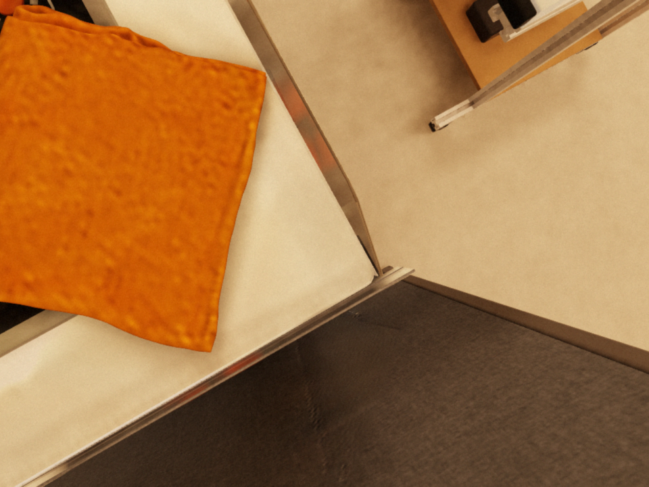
- sensor-to-orange cloth at (142, 247) distance: 0.19 m
- sensor-to-pixel (426, 316) distance: 0.58 m
- sensor-to-pixel (541, 423) distance: 0.32 m
- sensor-to-pixel (508, 70) distance: 0.72 m
